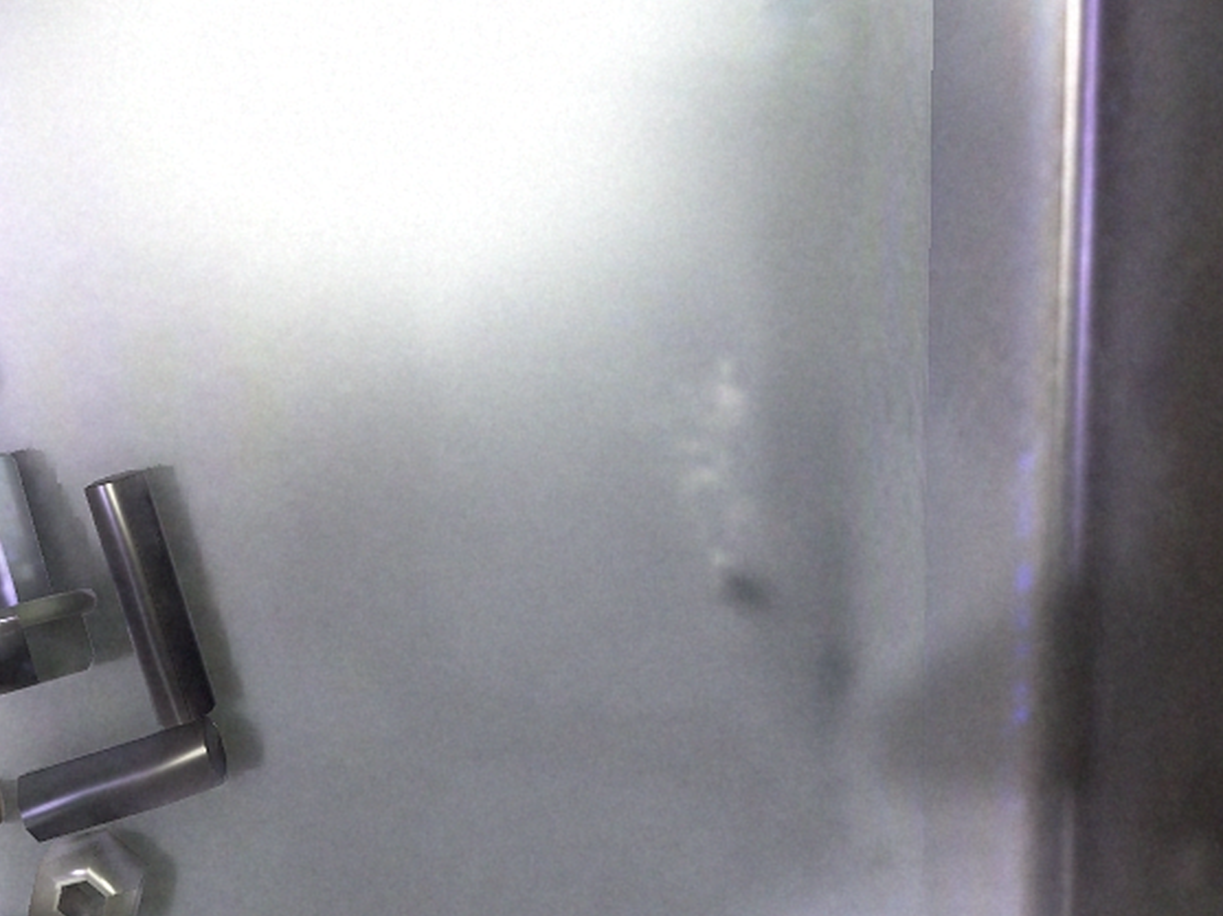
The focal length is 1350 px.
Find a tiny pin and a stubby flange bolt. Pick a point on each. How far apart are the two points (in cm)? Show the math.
Tiny pin: at (167, 627), depth ≈ 10.3 cm
Stubby flange bolt: at (16, 646), depth ≈ 9.8 cm
Offset across the image ≈ 1.0 cm
Depth offset = 10.3 − 9.8 = 0.5 cm
Straight-line distance = √(offset across the image² + depth offset²) = √(1.0² + 0.5²) = 1.1 cm
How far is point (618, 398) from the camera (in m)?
0.105
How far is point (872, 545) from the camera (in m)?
0.107
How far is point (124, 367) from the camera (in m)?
0.104
